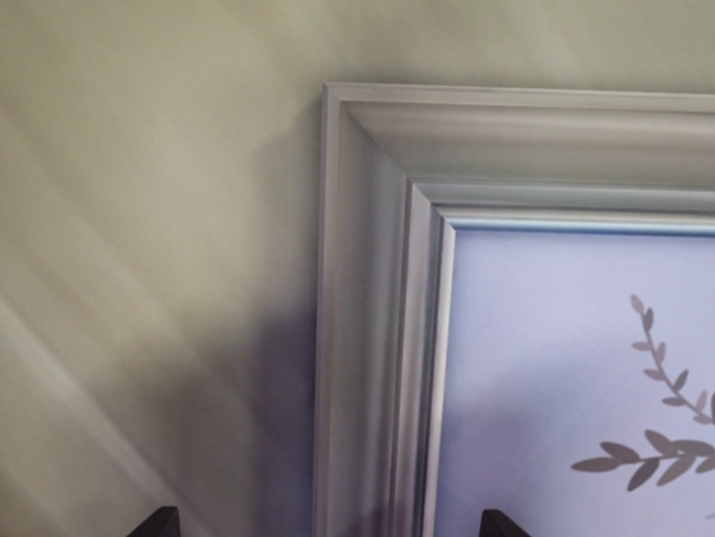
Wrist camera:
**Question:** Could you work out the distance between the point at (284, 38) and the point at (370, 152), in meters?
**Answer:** About 0.032 meters

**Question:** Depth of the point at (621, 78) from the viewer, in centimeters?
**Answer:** About 11.9 centimeters

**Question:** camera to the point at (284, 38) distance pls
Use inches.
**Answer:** About 4.5 inches

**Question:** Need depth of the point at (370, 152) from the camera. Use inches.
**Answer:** About 4.1 inches

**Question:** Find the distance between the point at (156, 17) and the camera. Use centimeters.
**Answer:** About 11.2 centimeters

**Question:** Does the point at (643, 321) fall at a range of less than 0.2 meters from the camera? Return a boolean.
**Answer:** True

